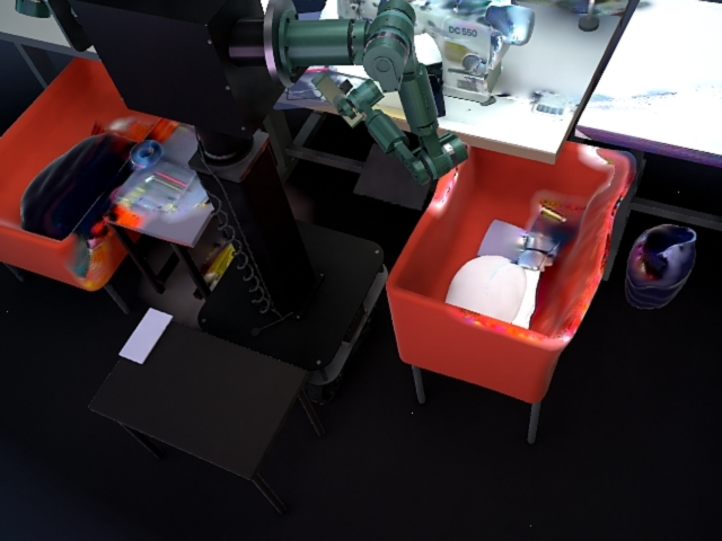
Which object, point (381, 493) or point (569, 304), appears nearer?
point (569, 304)

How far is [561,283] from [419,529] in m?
0.863

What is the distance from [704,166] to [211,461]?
2.094 meters

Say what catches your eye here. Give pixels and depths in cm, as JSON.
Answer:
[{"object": "red bin", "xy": [450, 290], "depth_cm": 195.4}, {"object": "small white rectangle", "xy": [159, 319], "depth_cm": 213.8}]

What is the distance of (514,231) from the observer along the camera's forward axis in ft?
6.728

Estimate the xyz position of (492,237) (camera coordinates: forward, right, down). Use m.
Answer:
(2.045, 0.374, -0.095)

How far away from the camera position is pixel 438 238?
6.318 feet

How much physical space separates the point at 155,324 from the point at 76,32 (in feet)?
2.985

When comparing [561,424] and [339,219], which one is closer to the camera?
[561,424]

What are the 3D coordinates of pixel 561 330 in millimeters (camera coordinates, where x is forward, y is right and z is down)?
(1615, 450, 136)

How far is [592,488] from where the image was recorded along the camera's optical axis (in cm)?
212.9

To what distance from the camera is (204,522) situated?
7.346ft

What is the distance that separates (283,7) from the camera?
131.0cm

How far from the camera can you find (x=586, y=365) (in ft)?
7.698

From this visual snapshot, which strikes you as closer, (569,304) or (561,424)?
(569,304)

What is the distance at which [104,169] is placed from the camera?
2.438 meters

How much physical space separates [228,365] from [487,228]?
2.754 feet

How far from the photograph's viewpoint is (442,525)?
83.90 inches
